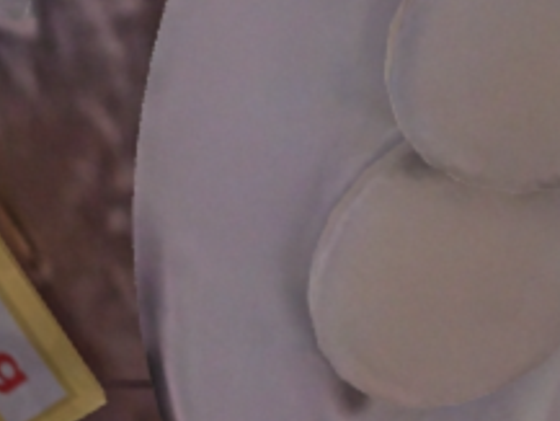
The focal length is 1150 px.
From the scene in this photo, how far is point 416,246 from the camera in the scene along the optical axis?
16.5cm

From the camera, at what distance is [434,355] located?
172 millimetres

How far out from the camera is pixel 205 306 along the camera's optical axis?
17.3 centimetres

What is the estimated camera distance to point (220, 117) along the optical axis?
0.161 m

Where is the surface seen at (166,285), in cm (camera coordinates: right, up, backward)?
(-1.7, -1.1, -17.3)

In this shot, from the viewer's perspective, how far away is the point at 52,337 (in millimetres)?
231

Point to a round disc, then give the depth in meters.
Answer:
(558,50), 0.147 meters

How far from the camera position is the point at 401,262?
165 mm

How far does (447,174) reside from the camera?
16.1 centimetres

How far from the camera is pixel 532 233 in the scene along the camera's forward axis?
166 mm
